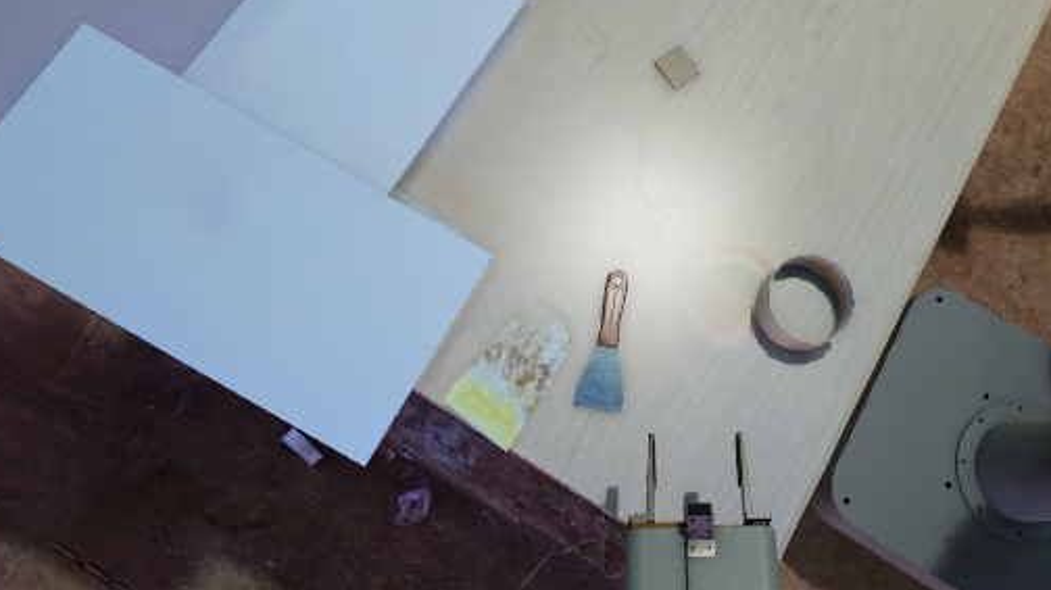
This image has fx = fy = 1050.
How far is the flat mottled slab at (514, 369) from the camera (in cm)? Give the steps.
Actual size: about 17.2 cm
Edges: (473, 425), (558, 312)
Size in the image = sqrt((558 - 473)^2 + (425 - 312)^2) = 141 px
Depth = focal length * actual size / size in the image = 1050 * 17.2 / 141 = 128.1 cm
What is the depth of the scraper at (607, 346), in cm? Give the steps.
Actual size: about 17.3 cm
Edges: (597, 408), (620, 271)
Size in the image = sqrt((620 - 597)^2 + (408 - 271)^2) = 139 px
Depth = focal length * actual size / size in the image = 1050 * 17.3 / 139 = 130.7 cm
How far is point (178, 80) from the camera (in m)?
1.305
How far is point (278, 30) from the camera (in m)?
1.363
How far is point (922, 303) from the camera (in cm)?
204.8
